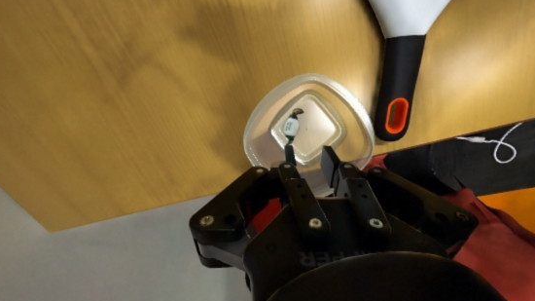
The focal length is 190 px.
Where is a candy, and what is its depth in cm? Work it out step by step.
Pixel: (290, 130)
Endpoints: (286, 138), (298, 108)
Span in the image = √((298 - 286)² + (138 - 108)²) = 32 px
Real span ≈ 3.9 cm
Distance from the camera = focal length × real span / span in the image = 190 × 3.9 / 32 = 23.2 cm
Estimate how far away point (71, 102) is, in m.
0.268
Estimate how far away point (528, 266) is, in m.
0.257
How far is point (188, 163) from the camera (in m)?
0.291
